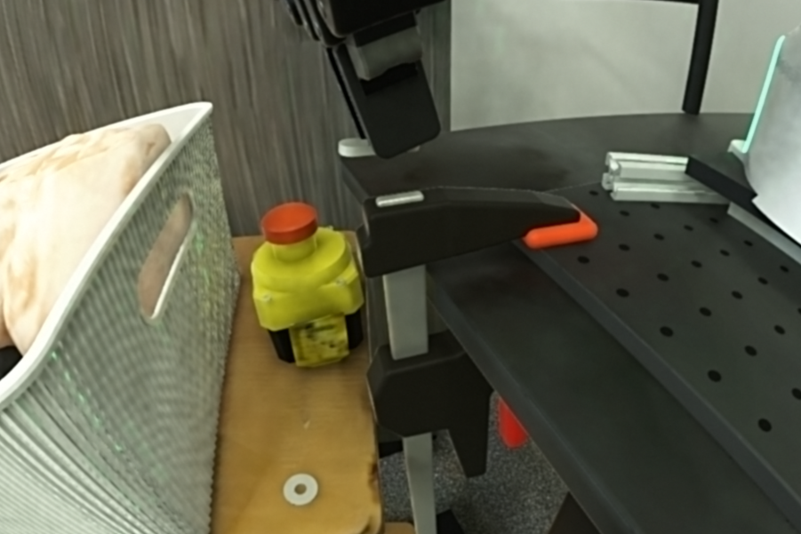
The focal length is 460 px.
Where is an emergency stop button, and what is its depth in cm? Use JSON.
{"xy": [292, 292], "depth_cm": 26.1}
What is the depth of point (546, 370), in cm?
15.5
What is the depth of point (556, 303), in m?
0.183
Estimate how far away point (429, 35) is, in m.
0.506
